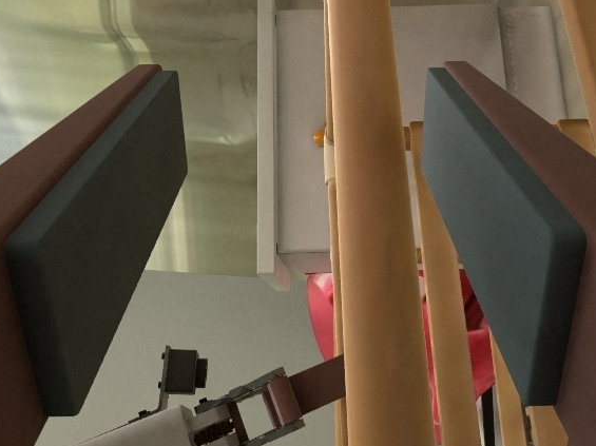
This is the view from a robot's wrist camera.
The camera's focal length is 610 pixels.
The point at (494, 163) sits 6.6 cm from the camera.
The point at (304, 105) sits 87.0 cm from the camera.
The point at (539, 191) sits 5.8 cm from the camera.
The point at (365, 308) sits 12.7 cm from the camera.
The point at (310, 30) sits 89.1 cm from the camera.
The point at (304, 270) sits 106.4 cm from the camera.
